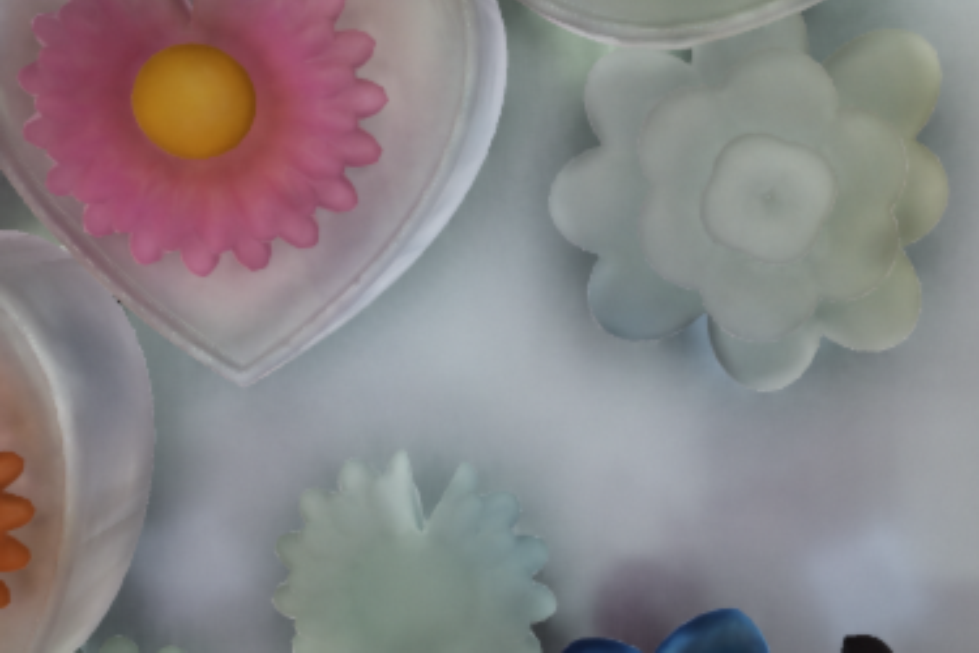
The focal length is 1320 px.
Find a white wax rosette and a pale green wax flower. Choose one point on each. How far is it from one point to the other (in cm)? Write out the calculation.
White wax rosette: at (834, 168), depth ≈ 12.1 cm
Pale green wax flower: at (479, 604), depth ≈ 13.3 cm
Gap across the image ≈ 5.5 cm
Depth gap = 13.3 - 12.1 = 1.2 cm
Total distance = √(gap across the image² + depth gap²) = √(5.5² + 1.2²) = 5.6 cm
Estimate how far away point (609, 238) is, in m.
0.126
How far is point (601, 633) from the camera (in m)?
0.137
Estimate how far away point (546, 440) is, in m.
0.135
